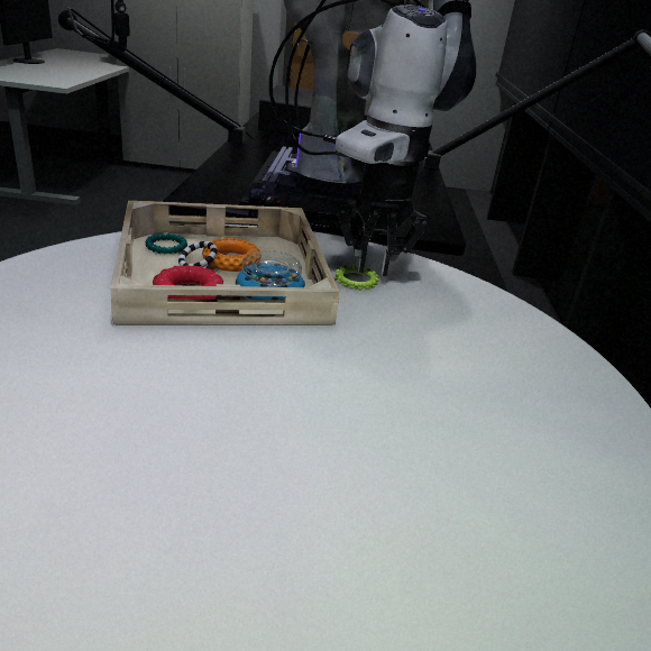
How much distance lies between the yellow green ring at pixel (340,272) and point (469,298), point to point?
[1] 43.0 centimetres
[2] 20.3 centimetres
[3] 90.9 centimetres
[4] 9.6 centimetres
2

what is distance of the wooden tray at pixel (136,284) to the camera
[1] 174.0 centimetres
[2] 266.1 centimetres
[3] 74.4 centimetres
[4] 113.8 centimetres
3

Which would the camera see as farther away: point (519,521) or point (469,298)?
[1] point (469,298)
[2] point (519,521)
1

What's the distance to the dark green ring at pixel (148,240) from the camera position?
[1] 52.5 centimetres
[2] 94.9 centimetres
2

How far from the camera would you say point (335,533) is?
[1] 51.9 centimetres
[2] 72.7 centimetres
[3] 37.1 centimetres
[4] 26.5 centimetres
1

